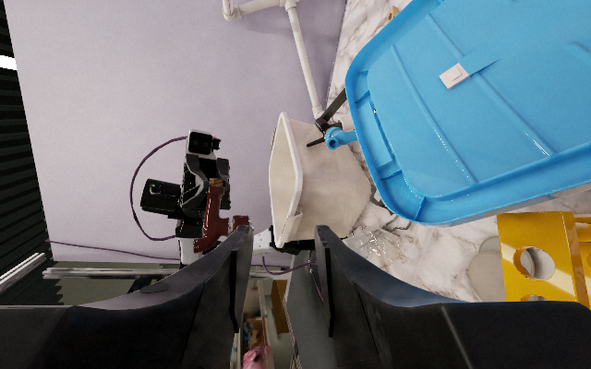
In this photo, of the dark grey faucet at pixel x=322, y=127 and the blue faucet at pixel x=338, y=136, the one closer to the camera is the blue faucet.
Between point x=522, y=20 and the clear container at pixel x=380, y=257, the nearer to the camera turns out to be point x=522, y=20.
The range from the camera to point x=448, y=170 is 17.5 cm.
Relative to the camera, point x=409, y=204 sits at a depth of 19.5 cm.
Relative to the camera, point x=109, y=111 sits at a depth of 73.8 cm.
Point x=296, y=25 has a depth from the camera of 71.2 cm.
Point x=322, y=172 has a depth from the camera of 47.0 cm.
